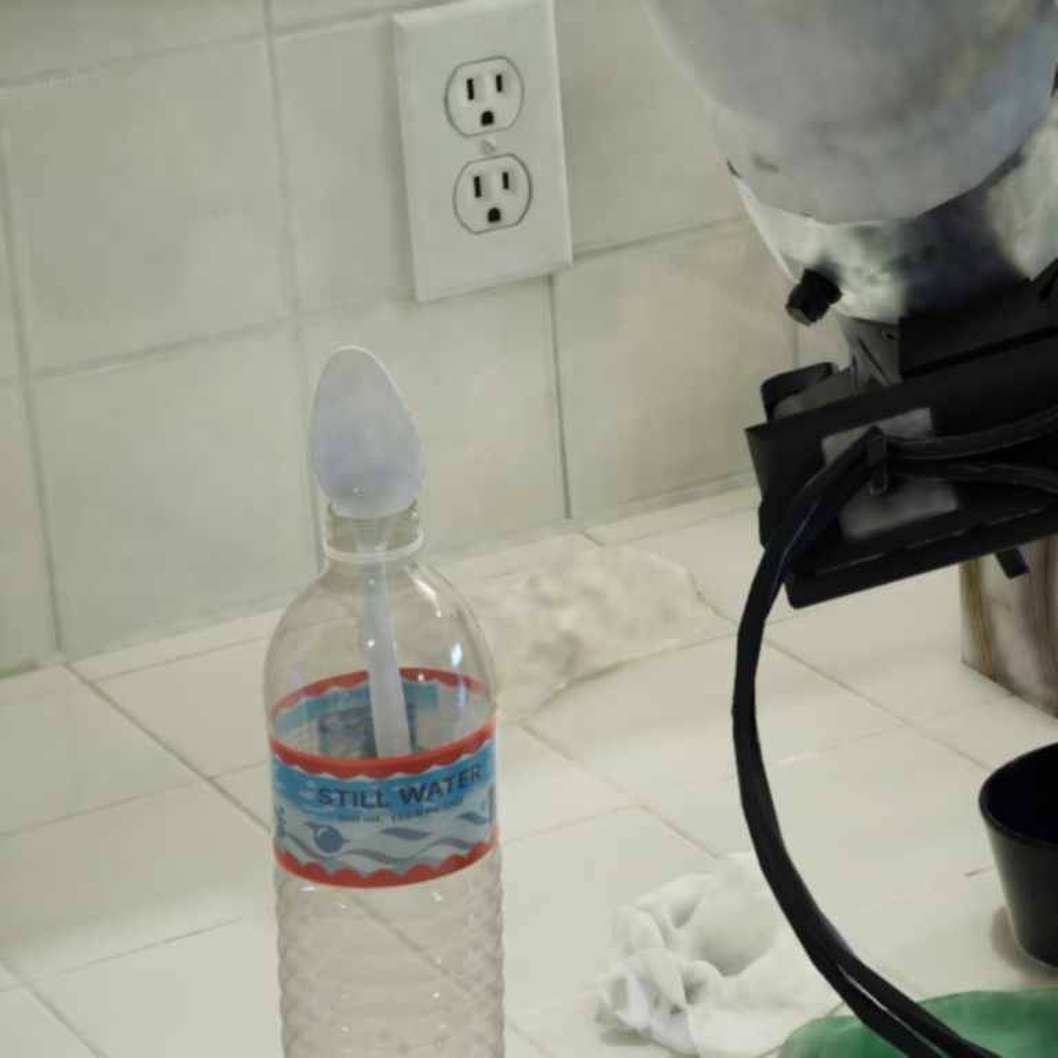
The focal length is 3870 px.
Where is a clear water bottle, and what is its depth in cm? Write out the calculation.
Location: (380, 944)
Edge pixels: (270, 784), (498, 777)
Apparent size = sqrt((498 - 270)^2 + (784 - 777)^2) = 228 px
Actual size ≈ 6.2 cm
Distance = focal length * actual size / apparent size = 3870 * 6.2 / 228 = 105.2 cm
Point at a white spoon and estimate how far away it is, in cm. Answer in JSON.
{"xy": [375, 422], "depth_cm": 102.7}
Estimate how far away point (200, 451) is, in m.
1.47
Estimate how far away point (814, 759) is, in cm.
133.2
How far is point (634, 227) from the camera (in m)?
1.54
